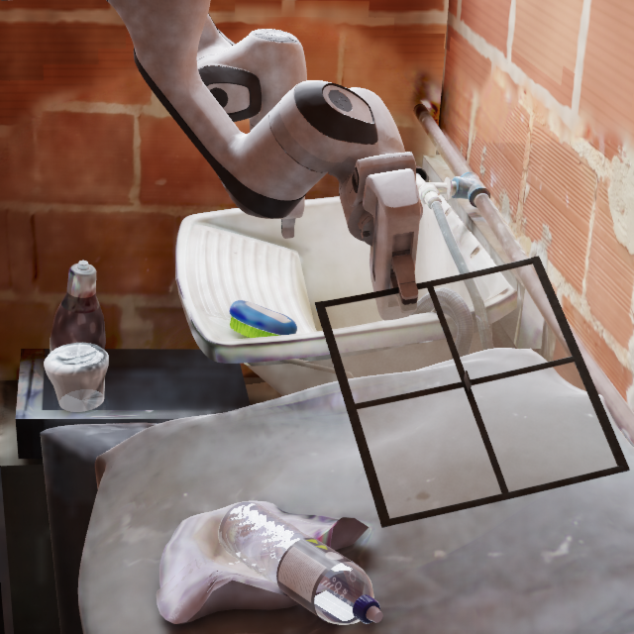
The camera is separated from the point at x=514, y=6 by 1.96 m.
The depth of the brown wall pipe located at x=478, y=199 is 2.05 m.
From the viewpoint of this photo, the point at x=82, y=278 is 2.23 m away.
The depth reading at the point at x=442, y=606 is 1.19 m.
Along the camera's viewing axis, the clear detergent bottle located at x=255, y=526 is 1.26 m out.
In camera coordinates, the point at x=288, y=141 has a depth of 1.38 m.
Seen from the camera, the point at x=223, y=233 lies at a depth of 2.26 m.
